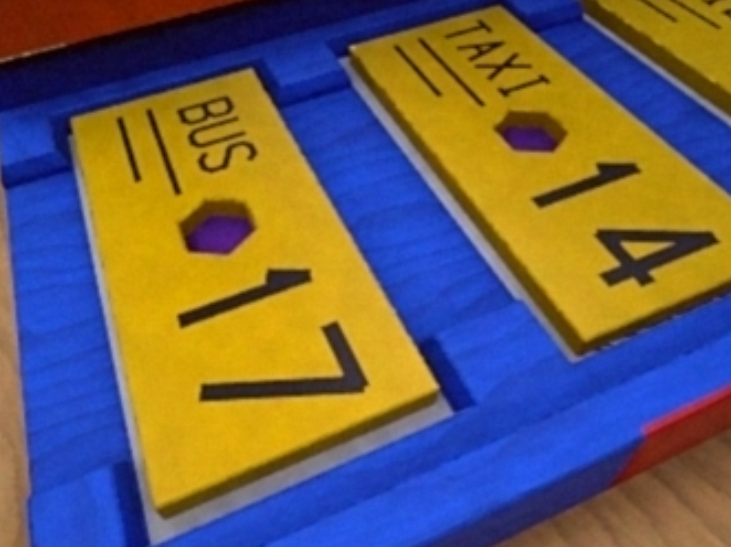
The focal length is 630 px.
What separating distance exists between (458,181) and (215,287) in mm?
42

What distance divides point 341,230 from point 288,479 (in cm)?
3.6

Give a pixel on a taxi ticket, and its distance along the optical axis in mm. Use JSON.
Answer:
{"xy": [621, 232], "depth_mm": 96}

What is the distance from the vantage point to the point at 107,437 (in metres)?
0.081

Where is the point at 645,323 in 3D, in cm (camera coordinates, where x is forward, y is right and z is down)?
(8.9, 3.8, 0.6)

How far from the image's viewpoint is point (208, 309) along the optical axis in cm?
8.7

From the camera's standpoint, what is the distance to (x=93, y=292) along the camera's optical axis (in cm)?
9.5

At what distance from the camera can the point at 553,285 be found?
90mm

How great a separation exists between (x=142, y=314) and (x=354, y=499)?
1.50 inches

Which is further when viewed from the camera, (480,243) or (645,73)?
(645,73)

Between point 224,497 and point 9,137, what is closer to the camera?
point 224,497

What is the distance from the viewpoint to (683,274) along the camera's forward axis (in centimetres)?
9.1

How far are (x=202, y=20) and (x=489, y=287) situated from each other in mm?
75

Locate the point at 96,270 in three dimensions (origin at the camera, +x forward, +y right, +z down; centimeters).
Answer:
(9.7, -4.2, -0.1)

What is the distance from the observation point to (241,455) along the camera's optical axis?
0.247ft

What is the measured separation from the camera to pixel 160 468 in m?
0.074

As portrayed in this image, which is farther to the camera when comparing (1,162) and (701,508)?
(1,162)

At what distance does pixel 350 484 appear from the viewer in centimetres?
7.3
